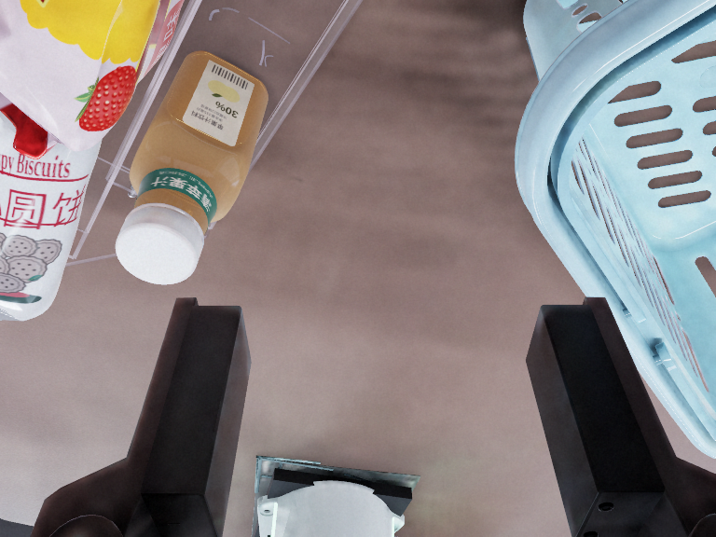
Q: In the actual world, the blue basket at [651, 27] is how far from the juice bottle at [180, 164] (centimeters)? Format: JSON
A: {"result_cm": 22.0}
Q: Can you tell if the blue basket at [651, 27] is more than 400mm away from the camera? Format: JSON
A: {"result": false}
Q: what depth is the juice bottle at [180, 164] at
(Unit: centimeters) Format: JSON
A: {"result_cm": 31.2}
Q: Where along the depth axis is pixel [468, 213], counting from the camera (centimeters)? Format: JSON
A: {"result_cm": 48.0}
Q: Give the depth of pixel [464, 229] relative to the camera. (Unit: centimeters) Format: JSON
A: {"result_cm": 49.1}
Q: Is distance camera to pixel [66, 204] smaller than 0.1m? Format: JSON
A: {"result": false}
